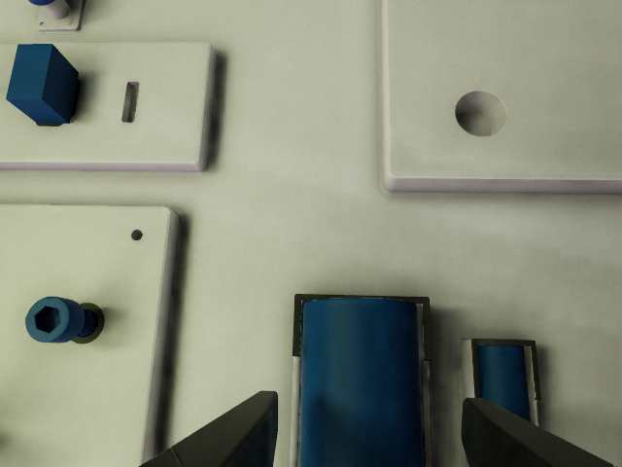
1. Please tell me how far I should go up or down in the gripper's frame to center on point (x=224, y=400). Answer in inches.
down by 0.6 inches
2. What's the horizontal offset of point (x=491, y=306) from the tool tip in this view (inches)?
right by 1.7 inches
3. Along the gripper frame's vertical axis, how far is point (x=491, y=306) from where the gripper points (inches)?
up by 0.5 inches
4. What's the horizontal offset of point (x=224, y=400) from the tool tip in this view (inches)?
left by 1.7 inches
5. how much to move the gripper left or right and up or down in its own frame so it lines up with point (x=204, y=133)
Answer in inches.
left by 2.2 inches; up by 2.8 inches
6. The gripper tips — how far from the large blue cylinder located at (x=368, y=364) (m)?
0.013 meters
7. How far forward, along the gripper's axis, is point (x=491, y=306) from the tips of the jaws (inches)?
1.8 inches
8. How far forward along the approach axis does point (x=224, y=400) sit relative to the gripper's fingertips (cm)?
3.4 centimeters
